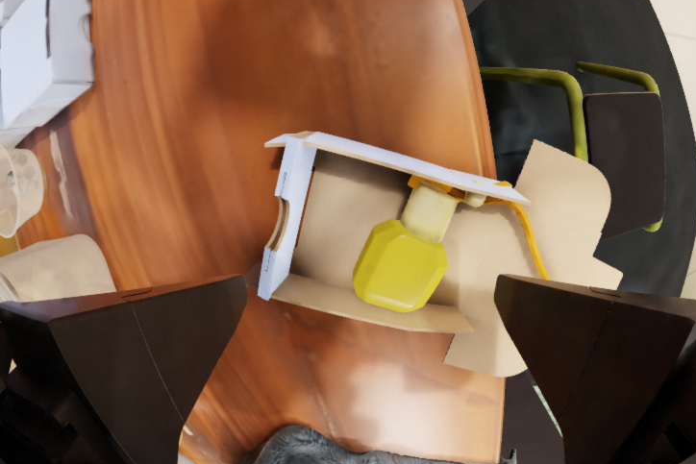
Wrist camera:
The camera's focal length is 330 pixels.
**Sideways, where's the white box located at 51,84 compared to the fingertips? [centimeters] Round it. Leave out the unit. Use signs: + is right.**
-16

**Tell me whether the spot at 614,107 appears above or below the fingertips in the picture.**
above

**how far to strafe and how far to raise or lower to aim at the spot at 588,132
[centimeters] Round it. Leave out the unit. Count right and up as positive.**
[29, 6]

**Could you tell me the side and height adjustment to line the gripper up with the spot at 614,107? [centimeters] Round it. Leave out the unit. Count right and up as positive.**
[34, 10]

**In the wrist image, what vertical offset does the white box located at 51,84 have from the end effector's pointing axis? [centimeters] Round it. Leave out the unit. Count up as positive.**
9

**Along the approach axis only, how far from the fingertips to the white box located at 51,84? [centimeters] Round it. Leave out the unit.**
2

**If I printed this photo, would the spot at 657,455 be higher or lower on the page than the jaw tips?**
lower

